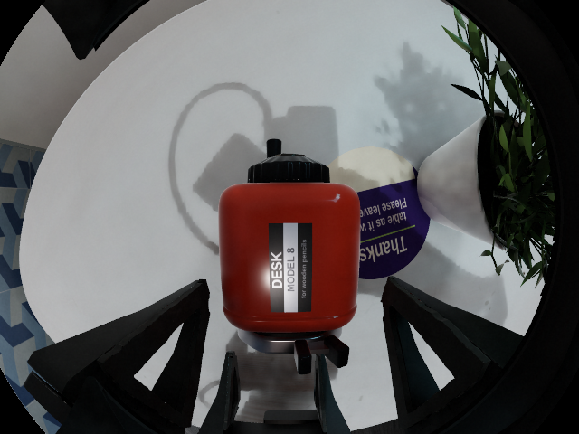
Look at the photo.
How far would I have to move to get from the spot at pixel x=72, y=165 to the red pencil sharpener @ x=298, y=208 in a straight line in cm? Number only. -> 31.0
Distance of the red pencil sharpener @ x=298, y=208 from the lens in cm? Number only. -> 8.2
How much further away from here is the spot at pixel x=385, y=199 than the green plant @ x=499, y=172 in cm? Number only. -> 9.4
